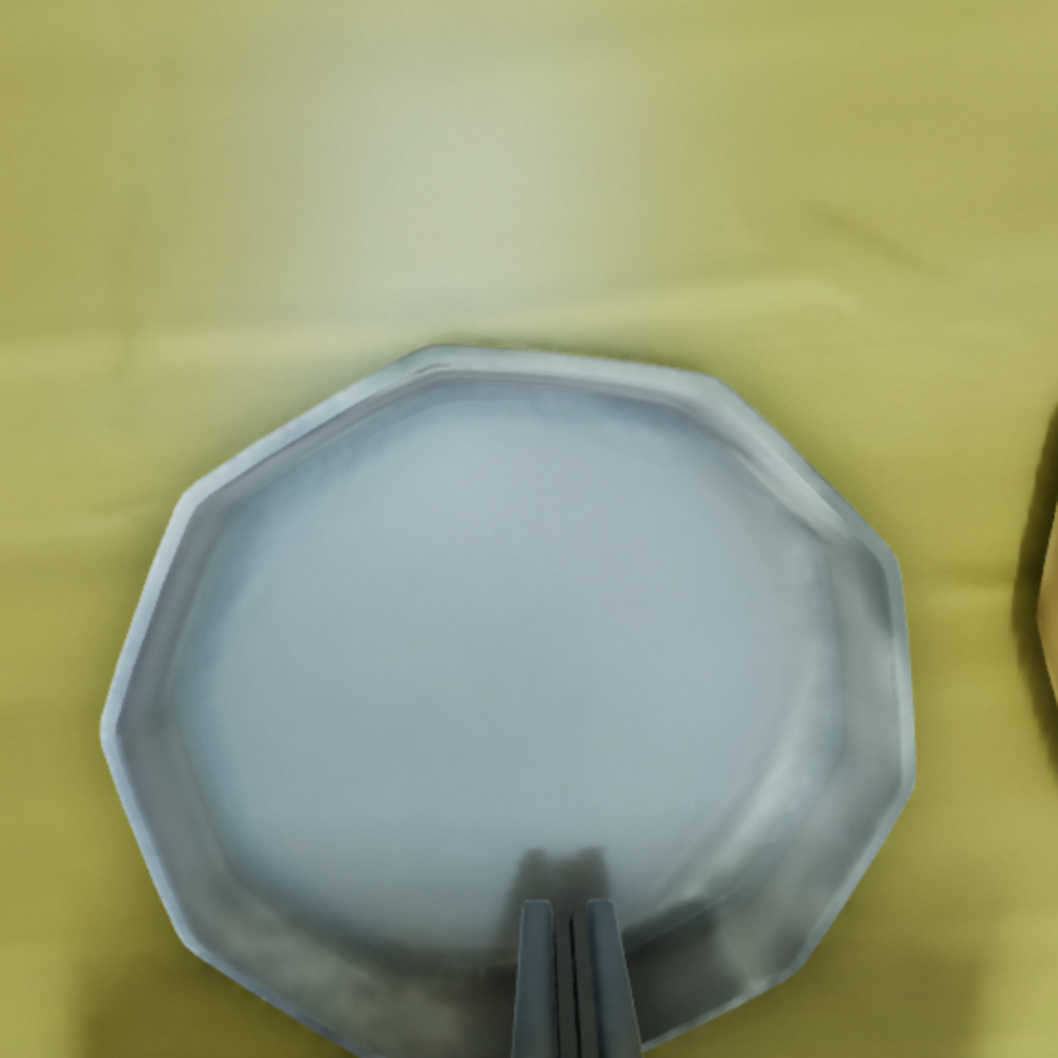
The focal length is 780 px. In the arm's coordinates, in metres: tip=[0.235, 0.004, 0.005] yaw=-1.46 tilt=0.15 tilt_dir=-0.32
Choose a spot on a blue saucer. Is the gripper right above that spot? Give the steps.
Blue saucer: pixel (645, 645)
Going straight down, the gripper lands at: (559, 908)
Offset right in the picture ≈ 0.013 m
Offset up in the picture ≈ 0.047 m
Picture right, in the arm's axes = (cos(yaw), sin(yaw)) = (cos(-1.46), sin(-1.46)) = (0.111, -0.994)
Picture up, in the arm's axes = (-sin(yaw), cos(yaw)) = (0.994, 0.111)
Move = offset right × picture right + offset up × picture up = 0.013 × (0.111, -0.994) + 0.047 × (0.994, 0.111) = (0.048, -0.008) m
Target = tip + move = (0.235, 0.004) + (0.048, -0.008) = (0.283, -0.004) m
Length of the move = √(0.048² + (-0.008)²) = 0.049 m
Lined up (within 0.02 m)? 0.049 ≥ 0.02, so no
